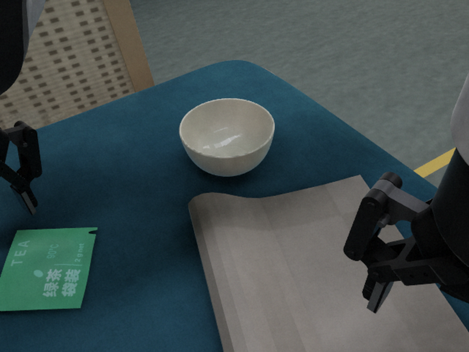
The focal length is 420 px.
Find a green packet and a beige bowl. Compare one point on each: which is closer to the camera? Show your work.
Green packet: at (64, 262), depth ≈ 44.4 cm
Beige bowl: at (220, 137), depth ≈ 57.1 cm
Depths: 44.4 < 57.1
Answer: green packet
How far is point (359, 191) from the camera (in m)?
0.49
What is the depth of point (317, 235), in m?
0.46
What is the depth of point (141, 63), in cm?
73.1
